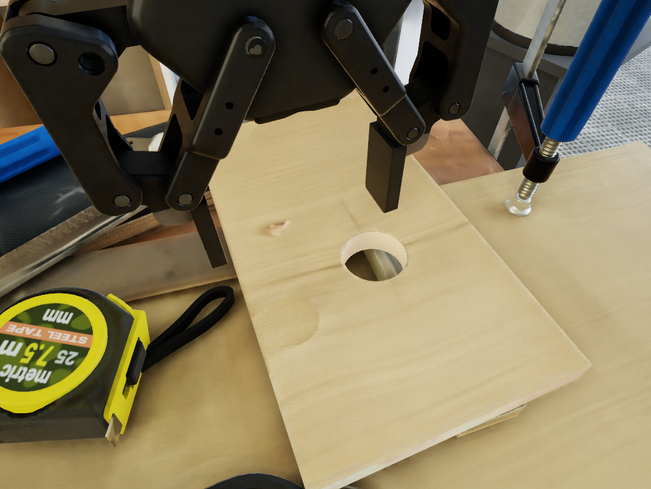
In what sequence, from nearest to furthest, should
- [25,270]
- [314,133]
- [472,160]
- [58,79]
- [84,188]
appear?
1. [58,79]
2. [84,188]
3. [25,270]
4. [314,133]
5. [472,160]

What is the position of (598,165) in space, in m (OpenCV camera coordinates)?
(0.234, -0.067, 0.358)

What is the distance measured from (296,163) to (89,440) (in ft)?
0.67

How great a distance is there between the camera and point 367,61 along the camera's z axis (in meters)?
0.13

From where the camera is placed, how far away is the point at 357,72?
0.422ft

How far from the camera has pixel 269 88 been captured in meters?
0.13

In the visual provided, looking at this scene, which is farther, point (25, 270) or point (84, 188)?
point (25, 270)

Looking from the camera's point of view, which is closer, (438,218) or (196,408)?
(196,408)

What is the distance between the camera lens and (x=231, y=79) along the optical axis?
11.5cm

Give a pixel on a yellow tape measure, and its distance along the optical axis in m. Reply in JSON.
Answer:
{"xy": [49, 333], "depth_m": 0.185}

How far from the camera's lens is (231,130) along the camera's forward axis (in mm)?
125

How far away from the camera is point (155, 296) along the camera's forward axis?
257 millimetres

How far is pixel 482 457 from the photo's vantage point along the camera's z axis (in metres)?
0.20

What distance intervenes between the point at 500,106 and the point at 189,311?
0.55 meters

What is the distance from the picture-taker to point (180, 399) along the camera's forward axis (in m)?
0.22

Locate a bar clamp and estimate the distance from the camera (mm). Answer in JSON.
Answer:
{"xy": [538, 146], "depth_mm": 285}

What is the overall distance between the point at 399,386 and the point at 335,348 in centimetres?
3.5

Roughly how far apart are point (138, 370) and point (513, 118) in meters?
0.32

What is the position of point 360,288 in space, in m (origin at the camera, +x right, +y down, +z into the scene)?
(0.019, 0.024, 0.229)
